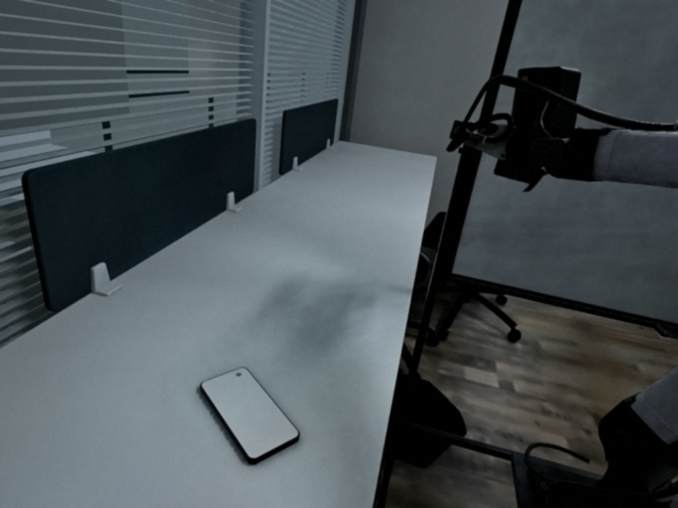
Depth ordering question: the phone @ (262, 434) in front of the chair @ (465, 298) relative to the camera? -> Yes
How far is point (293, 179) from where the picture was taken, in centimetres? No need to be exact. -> Roughly 171 cm
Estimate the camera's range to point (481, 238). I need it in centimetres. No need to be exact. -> Roughly 89 cm
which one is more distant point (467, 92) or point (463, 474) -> Point (467, 92)
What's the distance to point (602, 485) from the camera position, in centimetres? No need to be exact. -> Roughly 51 cm
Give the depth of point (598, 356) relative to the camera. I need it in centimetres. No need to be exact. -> Roughly 220 cm
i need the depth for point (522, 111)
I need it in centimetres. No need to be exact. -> Roughly 54 cm
